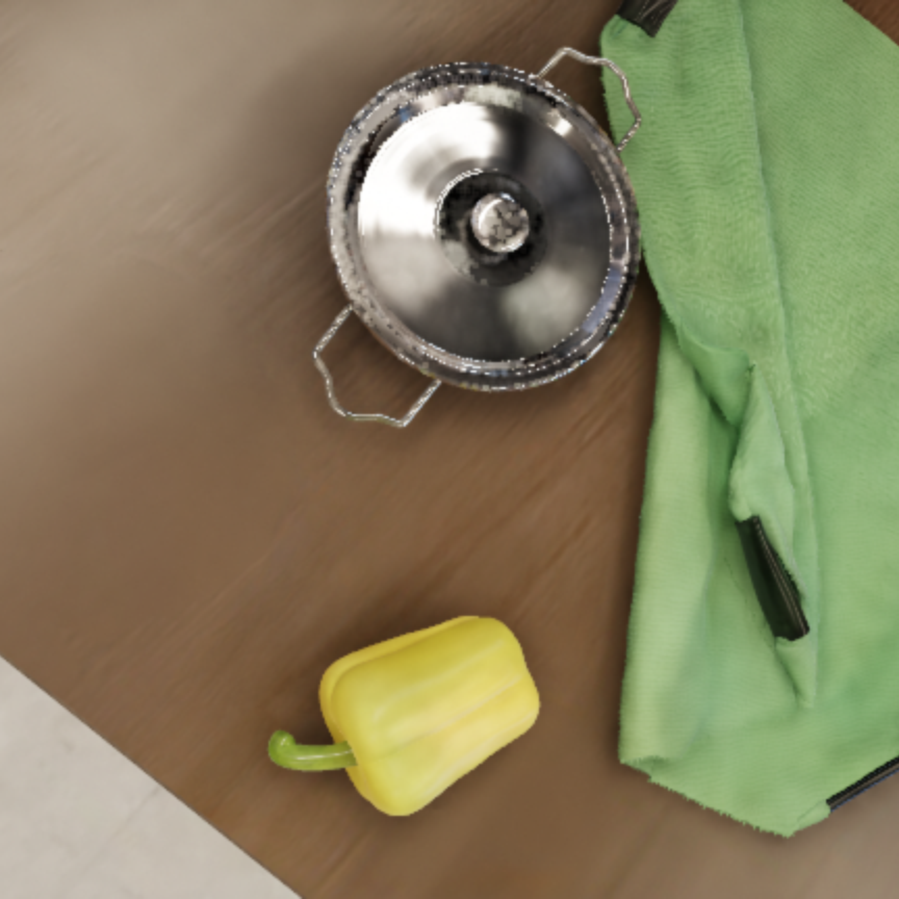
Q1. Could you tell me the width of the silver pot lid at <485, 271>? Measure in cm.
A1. I'd say 9.8 cm.

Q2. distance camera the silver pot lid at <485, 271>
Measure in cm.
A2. Maybe 30.8 cm.

